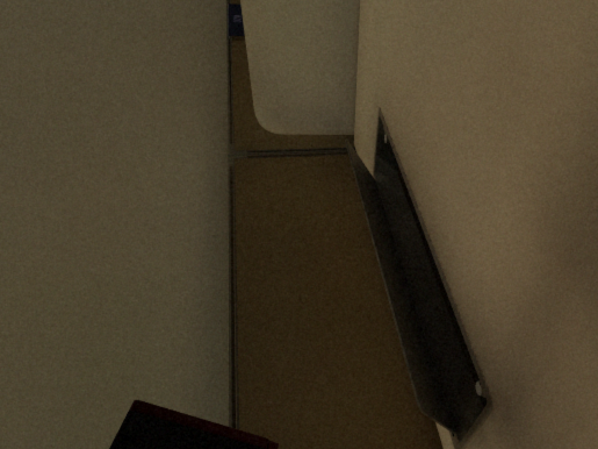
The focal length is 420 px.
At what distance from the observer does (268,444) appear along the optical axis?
213 millimetres

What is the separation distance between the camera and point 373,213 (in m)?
0.604

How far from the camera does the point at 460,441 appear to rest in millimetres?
403

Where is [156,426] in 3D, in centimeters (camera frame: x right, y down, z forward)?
(-6.3, 9.6, 20.1)

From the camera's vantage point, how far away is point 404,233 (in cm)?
65.9

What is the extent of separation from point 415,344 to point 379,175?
15.27 inches

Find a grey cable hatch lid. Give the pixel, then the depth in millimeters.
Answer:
(416,356), 431 millimeters

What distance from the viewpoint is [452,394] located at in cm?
44.8

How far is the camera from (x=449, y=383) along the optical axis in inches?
18.08

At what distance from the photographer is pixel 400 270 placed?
576 mm

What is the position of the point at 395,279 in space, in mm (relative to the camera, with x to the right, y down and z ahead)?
(129, 75, 524)

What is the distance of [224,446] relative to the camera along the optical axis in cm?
20.5
